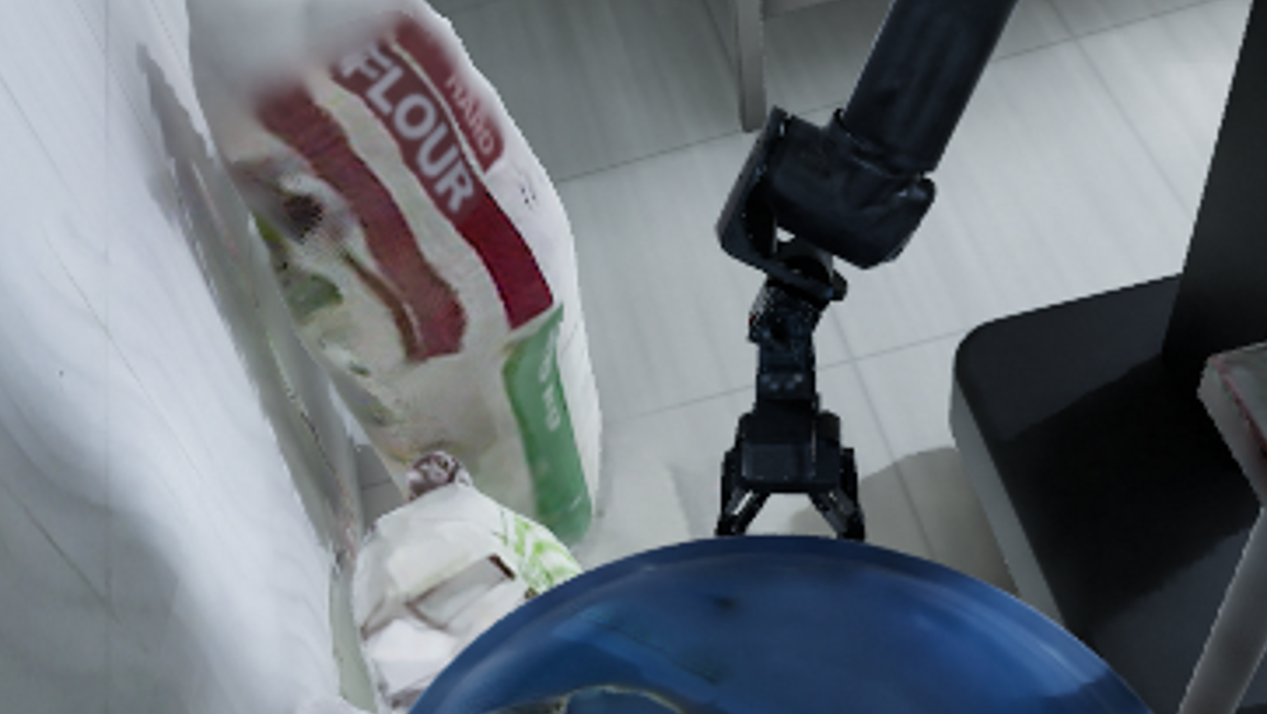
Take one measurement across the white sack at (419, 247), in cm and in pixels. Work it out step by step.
Real span ≈ 31.9 cm
Endpoints: (287, 306), (552, 189)
Span in pixels = √((552 − 287)² + (306 − 189)²) = 290 px
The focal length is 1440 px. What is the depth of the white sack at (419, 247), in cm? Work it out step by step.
Distance from the camera = focal length × real span / span in pixels = 1440 × 31.9 / 290 = 158.4 cm
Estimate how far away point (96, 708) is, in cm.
88.8
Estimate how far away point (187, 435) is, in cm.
124.3
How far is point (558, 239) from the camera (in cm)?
156.5
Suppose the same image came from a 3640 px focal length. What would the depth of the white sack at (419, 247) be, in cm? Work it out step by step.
Distance from the camera = focal length × real span / span in pixels = 3640 × 31.9 / 290 = 400.4 cm
